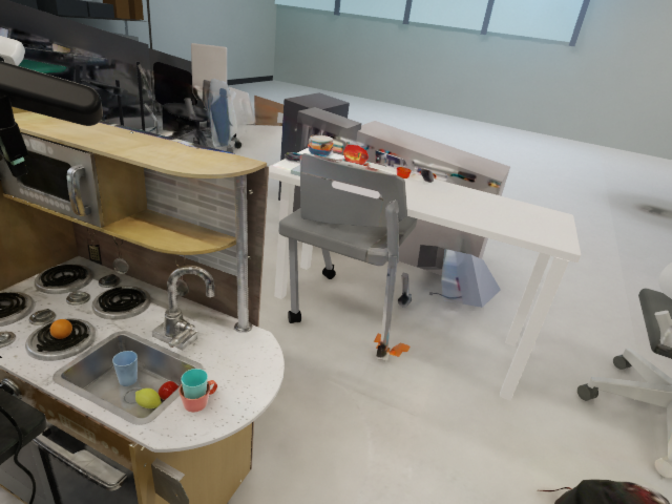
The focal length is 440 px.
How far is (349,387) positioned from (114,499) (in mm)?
943

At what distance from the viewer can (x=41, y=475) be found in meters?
1.050

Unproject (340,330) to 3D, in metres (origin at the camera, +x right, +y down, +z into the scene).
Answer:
(0.022, 0.360, 2.036)

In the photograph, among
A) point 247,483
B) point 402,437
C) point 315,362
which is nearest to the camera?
point 247,483

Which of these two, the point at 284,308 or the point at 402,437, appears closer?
the point at 402,437

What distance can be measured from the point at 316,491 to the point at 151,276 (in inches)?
31.63

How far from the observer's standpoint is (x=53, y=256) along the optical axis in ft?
4.021

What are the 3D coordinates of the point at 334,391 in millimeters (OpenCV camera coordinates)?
(-6, 535, 1703)

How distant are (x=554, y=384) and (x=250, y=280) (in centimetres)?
148.5

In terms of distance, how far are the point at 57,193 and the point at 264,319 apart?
1176mm

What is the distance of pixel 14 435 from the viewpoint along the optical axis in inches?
24.42

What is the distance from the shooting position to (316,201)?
5.663ft

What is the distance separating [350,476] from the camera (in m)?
1.395

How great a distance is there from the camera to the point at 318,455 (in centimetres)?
144.8

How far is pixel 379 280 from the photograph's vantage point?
2.462 m

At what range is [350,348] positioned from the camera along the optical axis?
1.934 meters

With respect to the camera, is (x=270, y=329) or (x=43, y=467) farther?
(x=270, y=329)
